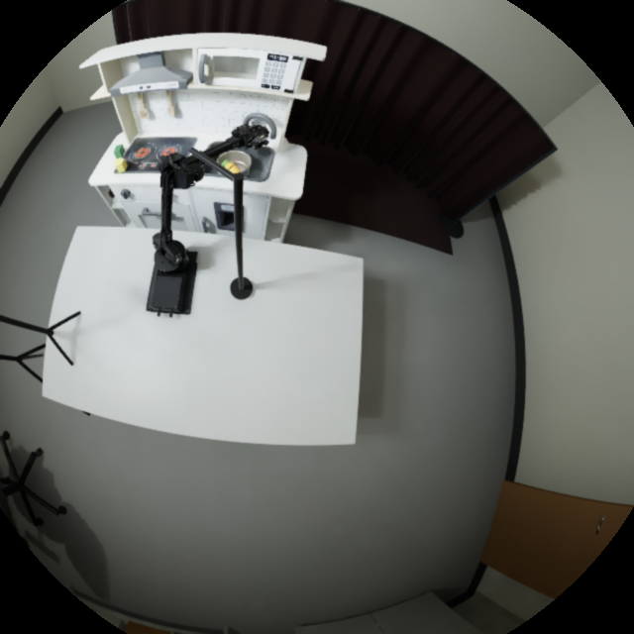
How do the spot at 111,173 and the spot at 301,457 compare, which is closer to the camera? -> the spot at 111,173
Need depth of the spot at 358,308 from the camera. -> roughly 33.1 inches
Tell me the distance between the camera and the microwave door near 242,68. -> roughly 16.4 inches
between the spot at 140,109 and the spot at 317,87 which is further from camera -> the spot at 317,87
Where along the depth axis is the spot at 217,324, counting from the camera? -> roughly 28.0 inches
depth from camera for the spot at 154,182 -> roughly 24.4 inches
